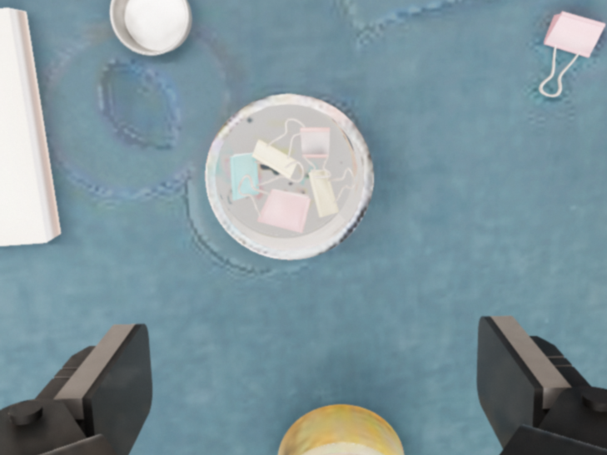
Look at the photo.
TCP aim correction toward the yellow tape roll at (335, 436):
right by 1 centimetre, down by 18 centimetres
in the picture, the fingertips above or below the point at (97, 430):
above
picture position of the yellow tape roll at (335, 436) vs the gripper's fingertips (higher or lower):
lower
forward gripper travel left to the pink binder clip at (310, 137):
28 centimetres
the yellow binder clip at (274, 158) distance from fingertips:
29 centimetres
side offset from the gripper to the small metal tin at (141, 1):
left by 11 centimetres
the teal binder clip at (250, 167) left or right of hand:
left
